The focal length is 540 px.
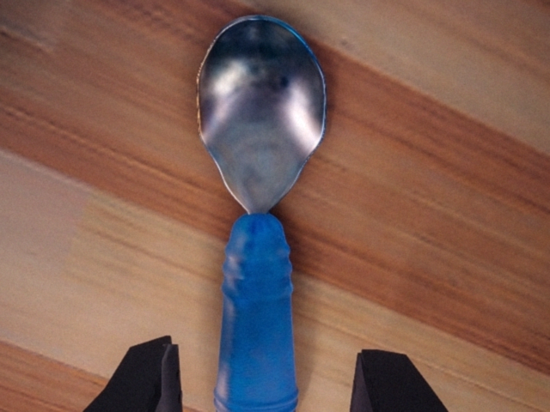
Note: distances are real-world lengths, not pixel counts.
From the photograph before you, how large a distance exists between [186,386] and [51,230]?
0.063 metres

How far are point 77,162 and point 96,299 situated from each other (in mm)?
41

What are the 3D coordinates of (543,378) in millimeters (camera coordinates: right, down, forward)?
(84, 54, 168)

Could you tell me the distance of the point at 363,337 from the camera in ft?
0.530

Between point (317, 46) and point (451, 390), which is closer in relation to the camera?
point (317, 46)

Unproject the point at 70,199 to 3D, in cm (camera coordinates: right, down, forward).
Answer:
(-5.5, -0.2, 14.5)

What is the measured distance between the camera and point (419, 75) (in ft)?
0.438

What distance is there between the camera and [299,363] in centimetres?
16.5

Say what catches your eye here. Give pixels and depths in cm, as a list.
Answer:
- blue handled metal spoon (265, 159): 13.8 cm

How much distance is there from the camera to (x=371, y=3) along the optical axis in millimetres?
127

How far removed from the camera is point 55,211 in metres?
0.146

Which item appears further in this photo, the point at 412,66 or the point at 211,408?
the point at 211,408

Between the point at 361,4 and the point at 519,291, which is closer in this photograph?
the point at 361,4

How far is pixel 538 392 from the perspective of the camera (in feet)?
0.557

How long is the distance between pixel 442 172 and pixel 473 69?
27 millimetres

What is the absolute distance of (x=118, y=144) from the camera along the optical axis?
0.139 meters

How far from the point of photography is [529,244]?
0.495 ft

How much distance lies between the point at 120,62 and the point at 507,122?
99 mm
